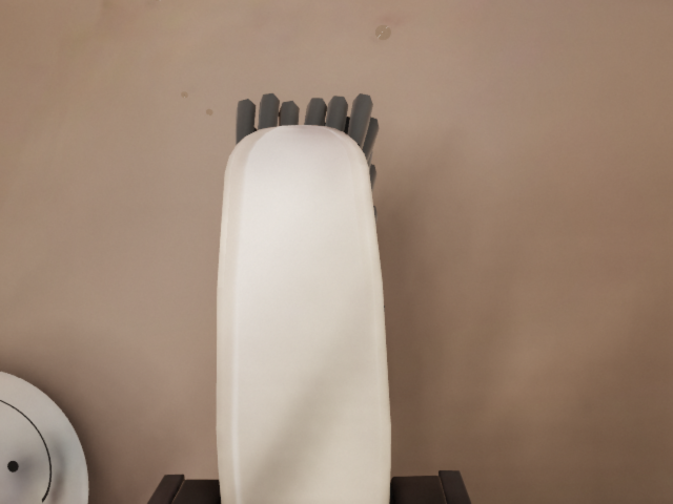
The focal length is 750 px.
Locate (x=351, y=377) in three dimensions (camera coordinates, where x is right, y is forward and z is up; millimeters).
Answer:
(3, 151, -25)

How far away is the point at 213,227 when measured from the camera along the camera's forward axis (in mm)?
278

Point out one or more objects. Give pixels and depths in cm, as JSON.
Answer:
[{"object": "white brush", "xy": [274, 193], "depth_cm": 15.6}]

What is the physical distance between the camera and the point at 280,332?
0.501 ft

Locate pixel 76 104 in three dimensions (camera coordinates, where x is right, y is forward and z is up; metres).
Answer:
(-0.098, 0.283, 0.056)

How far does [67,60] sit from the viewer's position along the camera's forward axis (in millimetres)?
285

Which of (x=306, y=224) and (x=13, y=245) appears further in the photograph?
(x=13, y=245)

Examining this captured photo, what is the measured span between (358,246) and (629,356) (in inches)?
6.28

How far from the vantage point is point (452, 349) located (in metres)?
0.27

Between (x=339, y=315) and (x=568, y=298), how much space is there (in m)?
0.15

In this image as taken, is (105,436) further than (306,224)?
Yes

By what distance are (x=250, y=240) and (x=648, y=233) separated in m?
0.18

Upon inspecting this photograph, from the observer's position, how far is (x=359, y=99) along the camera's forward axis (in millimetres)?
191

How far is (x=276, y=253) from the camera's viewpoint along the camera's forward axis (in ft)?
0.51

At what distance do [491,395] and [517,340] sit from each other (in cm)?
2.2

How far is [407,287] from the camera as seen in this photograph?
0.902 feet

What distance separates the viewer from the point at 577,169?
0.28 m
